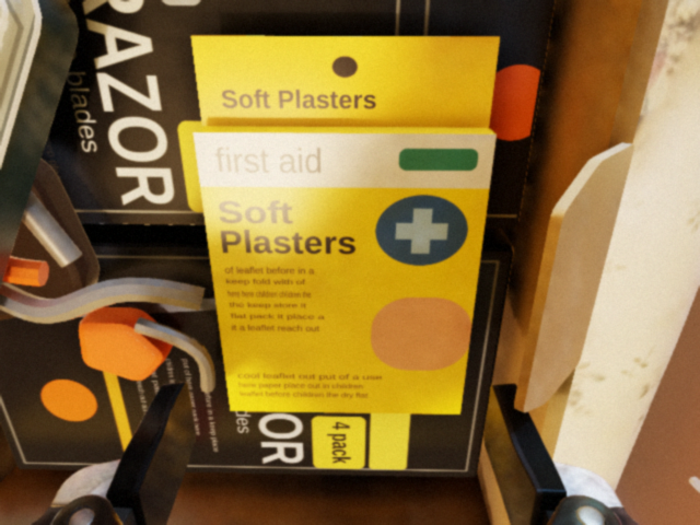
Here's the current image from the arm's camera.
- between the point at (63, 372) and the point at (218, 117) which is further from camera
- The point at (63, 372).
- For the log: distance between the yellow small box at pixel (342, 129) and the point at (479, 343)? Round it.
- 4 inches.
- In this picture, how far from the camera is the yellow small box at pixel (342, 129)? Round it.
- 5 inches.
- From the camera, how far is the point at (182, 286)? Round it.
- 6 inches.
- Which is the far one, the point at (196, 0) or the point at (479, 343)?
- The point at (479, 343).
- Distance of the point at (393, 477) from the lens? Round it.
- 9 inches.
- What's the camera's distance to the point at (211, 375)? Round it.
- 7 inches.
